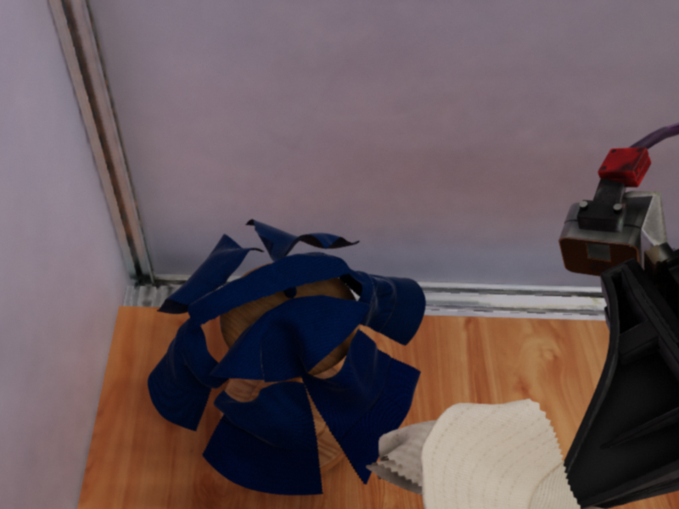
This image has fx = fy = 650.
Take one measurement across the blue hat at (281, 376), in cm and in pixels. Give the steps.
Actual size ≈ 26.4 cm
Endpoints: (260, 491), (309, 233)
Size in the image = √((309 − 260)² + (491 − 233)²) = 263 px
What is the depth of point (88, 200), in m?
0.724
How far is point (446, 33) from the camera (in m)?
0.608
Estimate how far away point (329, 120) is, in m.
0.698
